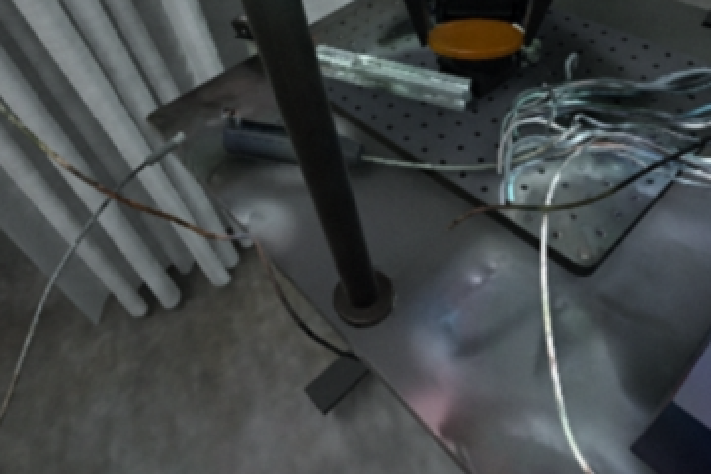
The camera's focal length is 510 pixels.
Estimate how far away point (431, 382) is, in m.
0.372
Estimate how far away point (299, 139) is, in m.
0.278
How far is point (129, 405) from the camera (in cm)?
123.7
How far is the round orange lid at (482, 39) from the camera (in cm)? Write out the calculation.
True size ~ 6.6 cm
Edge pixels: (426, 39), (523, 39)
Size in pixels = 523 - 426 = 97 px
Distance = focal length * true size / size in pixels = 510 * 6.6 / 97 = 34.7 cm
